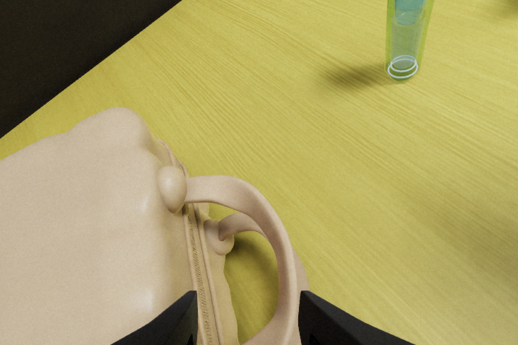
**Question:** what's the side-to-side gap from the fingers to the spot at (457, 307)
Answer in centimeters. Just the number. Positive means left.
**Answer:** -15.6

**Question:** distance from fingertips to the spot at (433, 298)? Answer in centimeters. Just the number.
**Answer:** 19.0

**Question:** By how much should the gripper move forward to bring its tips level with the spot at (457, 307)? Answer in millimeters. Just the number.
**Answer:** 93

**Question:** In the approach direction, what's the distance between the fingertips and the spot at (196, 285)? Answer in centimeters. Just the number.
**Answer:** 8.1

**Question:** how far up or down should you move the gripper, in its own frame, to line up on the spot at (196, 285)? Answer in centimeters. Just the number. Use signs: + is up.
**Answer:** -4.6

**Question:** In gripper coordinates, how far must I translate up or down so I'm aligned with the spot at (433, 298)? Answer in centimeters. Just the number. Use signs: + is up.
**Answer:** -7.1

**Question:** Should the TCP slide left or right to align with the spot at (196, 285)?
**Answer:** left

